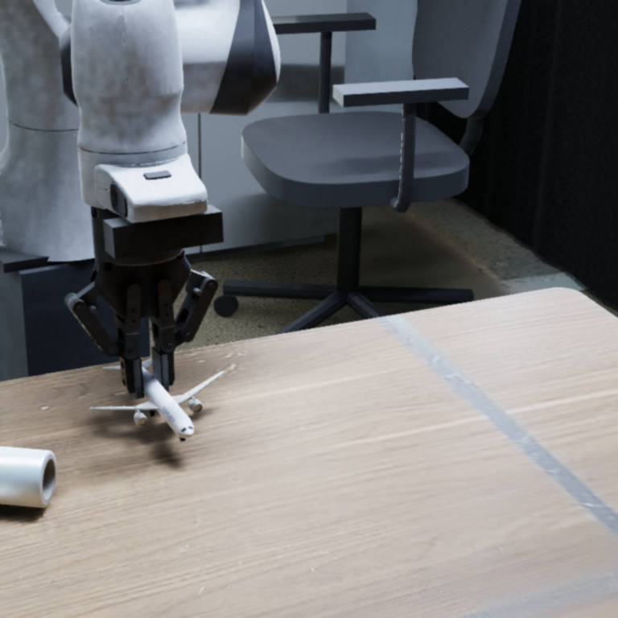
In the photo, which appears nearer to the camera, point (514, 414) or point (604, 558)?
point (604, 558)

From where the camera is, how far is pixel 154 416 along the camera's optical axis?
119.5 centimetres

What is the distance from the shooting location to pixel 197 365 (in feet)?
4.206

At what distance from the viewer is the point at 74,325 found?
150.0cm

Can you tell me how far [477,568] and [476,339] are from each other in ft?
1.237

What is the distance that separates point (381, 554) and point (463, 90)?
72.24 inches

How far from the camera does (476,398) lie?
4.055 ft

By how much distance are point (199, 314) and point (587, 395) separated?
35.9 cm

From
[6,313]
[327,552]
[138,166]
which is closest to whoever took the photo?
[327,552]

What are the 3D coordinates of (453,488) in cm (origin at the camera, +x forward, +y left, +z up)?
(110.0, -11.5, -14.3)

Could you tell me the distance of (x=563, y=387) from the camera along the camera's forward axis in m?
1.259

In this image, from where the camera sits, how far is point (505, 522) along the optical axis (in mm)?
1058

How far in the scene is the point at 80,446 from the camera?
45.16 inches

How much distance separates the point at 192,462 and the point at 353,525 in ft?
0.509

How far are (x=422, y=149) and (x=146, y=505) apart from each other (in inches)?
81.81

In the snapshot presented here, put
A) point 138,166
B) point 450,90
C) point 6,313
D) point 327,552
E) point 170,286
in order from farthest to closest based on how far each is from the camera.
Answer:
point 450,90 > point 6,313 > point 170,286 > point 138,166 > point 327,552

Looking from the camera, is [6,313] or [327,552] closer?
[327,552]

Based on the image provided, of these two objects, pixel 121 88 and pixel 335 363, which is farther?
pixel 335 363

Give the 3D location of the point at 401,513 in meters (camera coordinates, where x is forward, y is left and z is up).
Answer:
(1.066, -0.072, -0.158)

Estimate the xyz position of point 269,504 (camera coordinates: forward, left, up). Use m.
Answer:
(1.074, 0.031, -0.152)

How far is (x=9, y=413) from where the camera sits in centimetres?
119.4

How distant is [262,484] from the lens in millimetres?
1100

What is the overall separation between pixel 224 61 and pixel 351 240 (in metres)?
1.997
